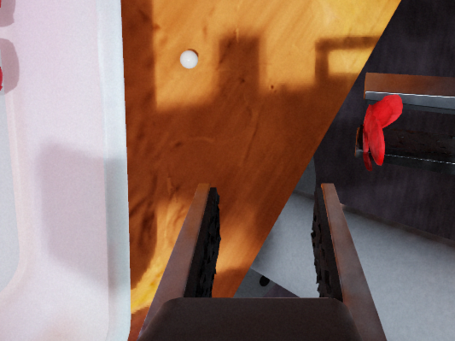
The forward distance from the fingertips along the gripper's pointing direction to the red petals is 3.8 cm.
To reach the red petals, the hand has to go right.
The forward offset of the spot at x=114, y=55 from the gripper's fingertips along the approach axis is 4.7 cm.
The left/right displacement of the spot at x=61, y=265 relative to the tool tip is 10.0 cm left.
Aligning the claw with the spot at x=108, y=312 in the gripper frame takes 7.1 cm left and 6.2 cm down.
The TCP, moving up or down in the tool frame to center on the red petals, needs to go 2.6 cm up.
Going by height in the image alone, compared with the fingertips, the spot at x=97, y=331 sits lower.
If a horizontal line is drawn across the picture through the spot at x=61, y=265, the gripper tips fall above it.
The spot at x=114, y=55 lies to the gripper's left.
